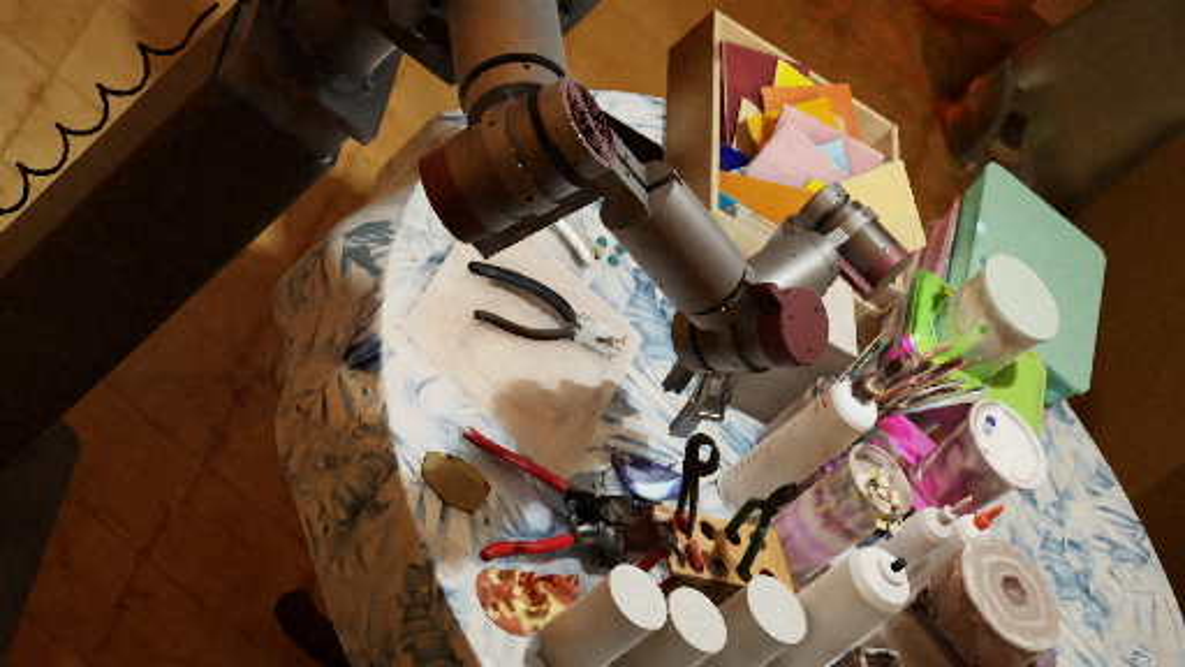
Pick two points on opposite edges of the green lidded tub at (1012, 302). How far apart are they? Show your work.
Real size ≈ 10.0 cm
Opposite edges: (963, 284), (1026, 351)
Apparent size = √((1026 − 963)² + (351 − 284)²) = 92 px
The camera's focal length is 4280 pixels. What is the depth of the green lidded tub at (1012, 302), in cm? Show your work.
Distance = focal length × real size / apparent size = 4280 × 10.0 / 92 = 465.2 cm
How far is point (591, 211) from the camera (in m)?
4.694
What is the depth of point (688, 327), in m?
4.021
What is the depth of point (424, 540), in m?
4.202
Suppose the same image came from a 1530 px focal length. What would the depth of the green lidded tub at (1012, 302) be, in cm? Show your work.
Distance = focal length × real size / apparent size = 1530 × 10.0 / 92 = 166.3 cm
